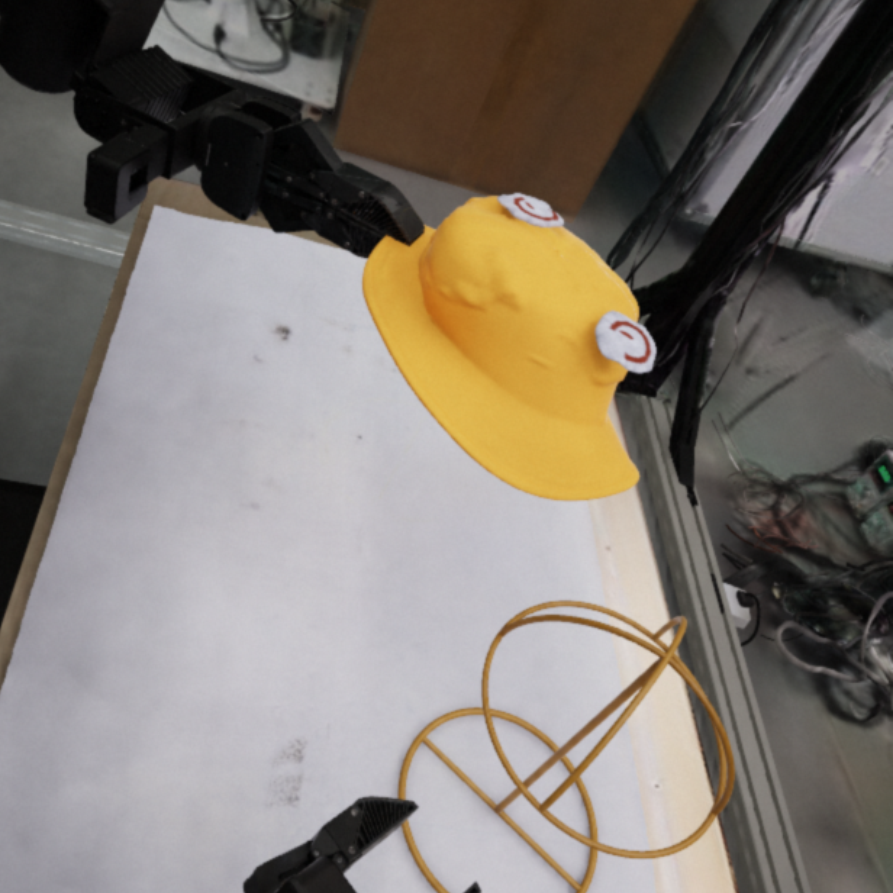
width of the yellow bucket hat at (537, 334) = 20.3 cm
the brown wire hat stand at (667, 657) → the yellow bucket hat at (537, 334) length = 19.7 cm
